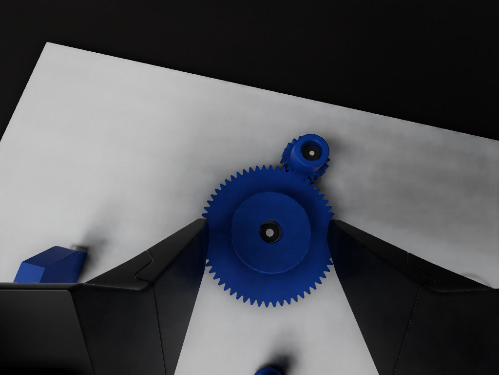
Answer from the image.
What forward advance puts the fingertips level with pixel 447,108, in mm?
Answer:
57
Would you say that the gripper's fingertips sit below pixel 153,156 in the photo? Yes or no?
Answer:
Yes.
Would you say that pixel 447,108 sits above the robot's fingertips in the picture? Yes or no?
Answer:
Yes.
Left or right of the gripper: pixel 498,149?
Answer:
right
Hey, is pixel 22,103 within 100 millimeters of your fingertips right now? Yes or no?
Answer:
No.
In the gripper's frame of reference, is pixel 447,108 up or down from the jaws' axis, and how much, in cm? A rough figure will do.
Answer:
up 5
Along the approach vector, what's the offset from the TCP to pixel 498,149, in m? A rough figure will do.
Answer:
0.04
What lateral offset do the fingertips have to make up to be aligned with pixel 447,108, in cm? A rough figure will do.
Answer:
right 11
